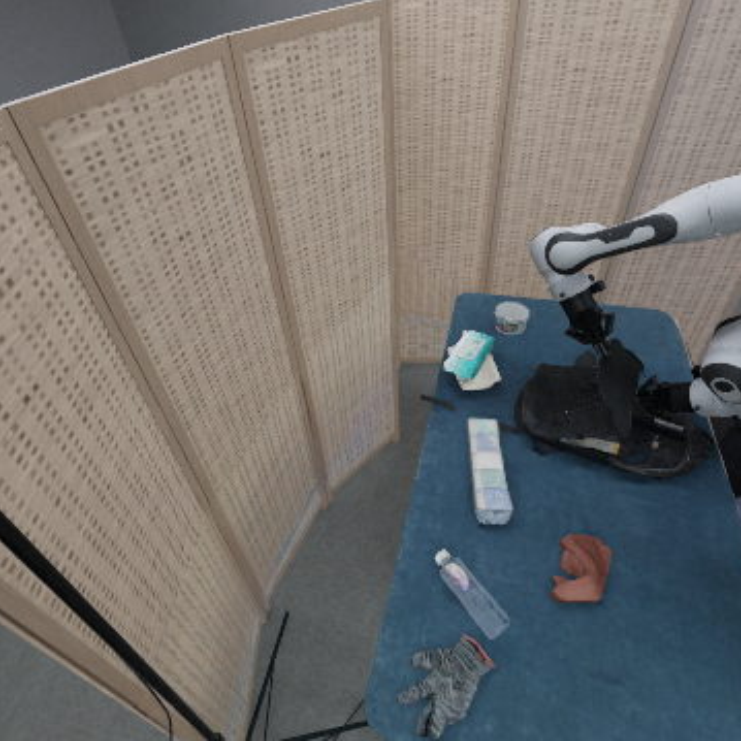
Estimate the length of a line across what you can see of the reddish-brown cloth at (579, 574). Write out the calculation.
True span ≈ 15.3 cm
Endpoints: (575, 602), (587, 534)
Span in the image = sqrt((587 - 575)^2 + (602 - 534)^2) = 69 px
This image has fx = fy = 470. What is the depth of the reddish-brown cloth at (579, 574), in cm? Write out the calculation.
Depth = focal length * true span / span in the image = 470 * 15.3 / 69 = 104.2 cm
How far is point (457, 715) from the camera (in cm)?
84.9
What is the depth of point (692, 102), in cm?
153.7
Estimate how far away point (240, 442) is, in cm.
130.6
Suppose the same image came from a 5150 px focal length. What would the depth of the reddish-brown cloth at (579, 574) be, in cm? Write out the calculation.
Depth = focal length * true span / span in the image = 5150 * 15.3 / 69 = 1142.0 cm
